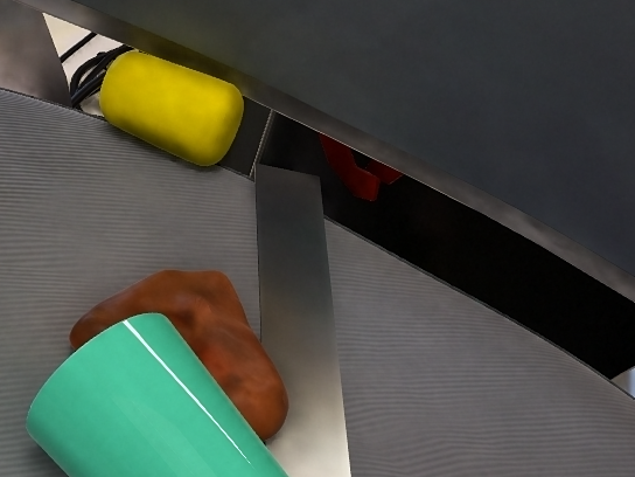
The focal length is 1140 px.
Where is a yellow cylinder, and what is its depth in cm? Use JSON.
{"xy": [159, 96], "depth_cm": 41.9}
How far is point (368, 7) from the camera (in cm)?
37.1
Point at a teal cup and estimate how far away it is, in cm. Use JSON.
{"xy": [175, 455], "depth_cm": 27.6}
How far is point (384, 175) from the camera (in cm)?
58.4
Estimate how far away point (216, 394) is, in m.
0.292
